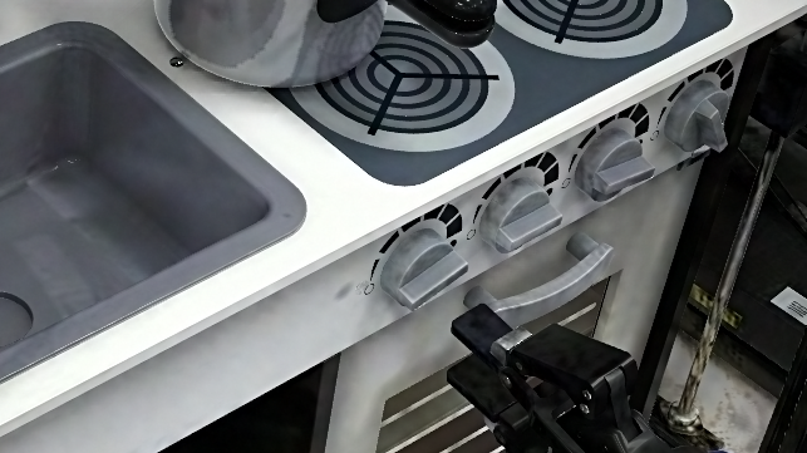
width across the hob knob at (424, 262) ... 4.0 cm
